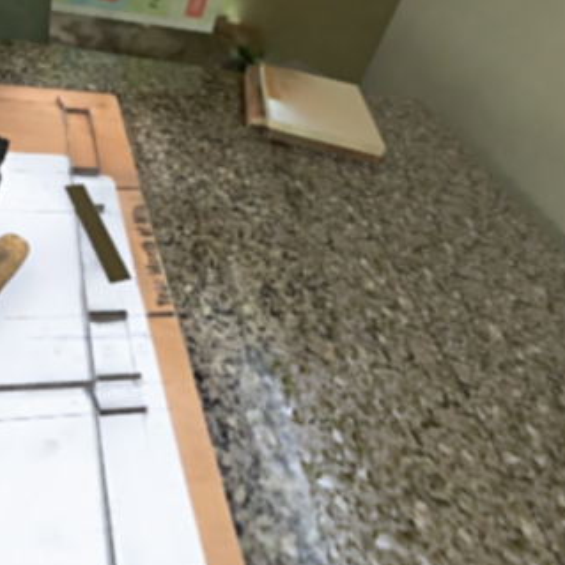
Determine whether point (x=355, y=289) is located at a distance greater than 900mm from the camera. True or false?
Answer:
False
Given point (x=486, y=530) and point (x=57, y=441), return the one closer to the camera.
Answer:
Between point (x=57, y=441) and point (x=486, y=530), the nearer to the camera turns out to be point (x=57, y=441).
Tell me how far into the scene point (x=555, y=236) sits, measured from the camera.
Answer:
The camera sees point (x=555, y=236) at a depth of 1012mm.
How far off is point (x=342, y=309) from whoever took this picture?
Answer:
Relative to the camera, point (x=342, y=309) sits at a depth of 609mm.
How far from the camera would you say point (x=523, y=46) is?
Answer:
Point (x=523, y=46) appears at a camera distance of 1046mm.
